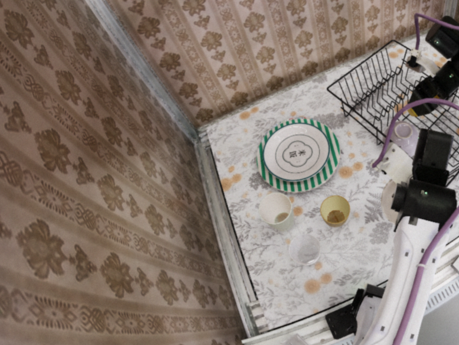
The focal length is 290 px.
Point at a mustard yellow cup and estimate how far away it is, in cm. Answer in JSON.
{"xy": [337, 213], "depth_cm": 72.7}
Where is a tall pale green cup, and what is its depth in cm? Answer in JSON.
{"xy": [279, 215], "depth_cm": 76.7}
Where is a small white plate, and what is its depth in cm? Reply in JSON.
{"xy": [307, 155], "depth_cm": 82.5}
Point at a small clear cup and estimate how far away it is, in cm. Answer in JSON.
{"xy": [305, 243], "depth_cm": 69.7}
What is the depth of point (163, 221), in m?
0.559
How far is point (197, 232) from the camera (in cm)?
71.7
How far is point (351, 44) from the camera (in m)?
1.001
